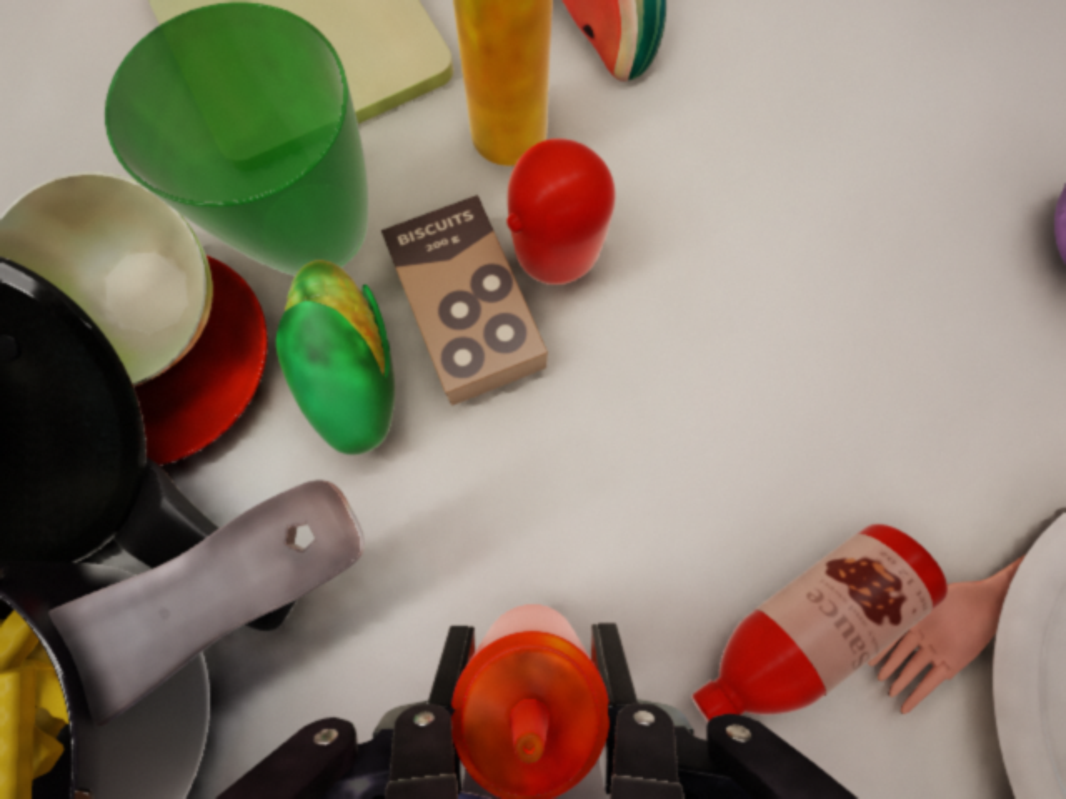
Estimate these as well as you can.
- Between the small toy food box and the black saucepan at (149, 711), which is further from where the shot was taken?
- The small toy food box.
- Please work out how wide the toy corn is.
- ~1.6 inches.
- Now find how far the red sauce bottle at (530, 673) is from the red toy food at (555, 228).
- ~5.7 inches.
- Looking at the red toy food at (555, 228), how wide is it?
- ~1.5 inches.
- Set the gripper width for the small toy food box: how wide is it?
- ~1.7 inches.
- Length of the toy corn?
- ~3.0 inches.
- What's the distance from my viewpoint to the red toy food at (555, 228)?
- ~8.3 inches.
